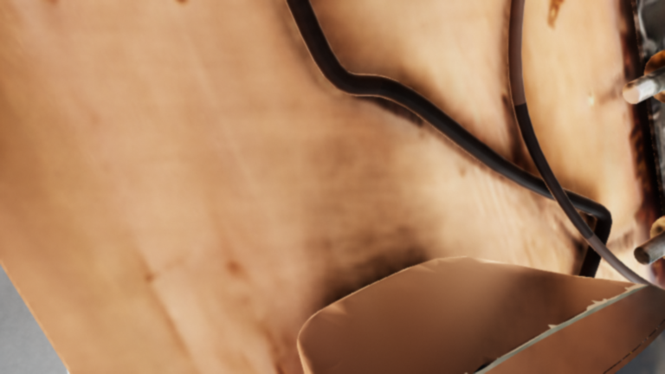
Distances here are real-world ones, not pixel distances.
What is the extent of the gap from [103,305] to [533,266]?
120 mm

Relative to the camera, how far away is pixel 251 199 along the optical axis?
13.2 centimetres

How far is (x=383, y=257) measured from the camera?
0.498 ft

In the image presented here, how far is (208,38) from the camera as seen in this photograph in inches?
4.76

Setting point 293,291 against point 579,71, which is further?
point 579,71

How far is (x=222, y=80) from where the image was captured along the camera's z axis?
0.407 feet

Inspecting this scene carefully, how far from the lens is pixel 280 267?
139 mm

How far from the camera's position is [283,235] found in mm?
138

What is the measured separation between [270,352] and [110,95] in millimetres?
69

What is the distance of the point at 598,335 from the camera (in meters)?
0.10

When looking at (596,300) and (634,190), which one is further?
(634,190)

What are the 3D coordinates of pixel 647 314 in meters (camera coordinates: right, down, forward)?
(0.056, 0.023, 0.107)

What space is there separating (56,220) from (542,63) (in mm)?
126

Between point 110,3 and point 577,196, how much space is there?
13.3cm

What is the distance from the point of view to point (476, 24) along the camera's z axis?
151 millimetres

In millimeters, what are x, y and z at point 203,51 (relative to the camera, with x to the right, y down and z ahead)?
(-26, -27, 121)

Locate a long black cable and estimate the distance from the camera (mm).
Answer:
(310, 35), 126 mm

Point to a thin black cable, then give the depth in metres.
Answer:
(525, 125), 0.157 metres
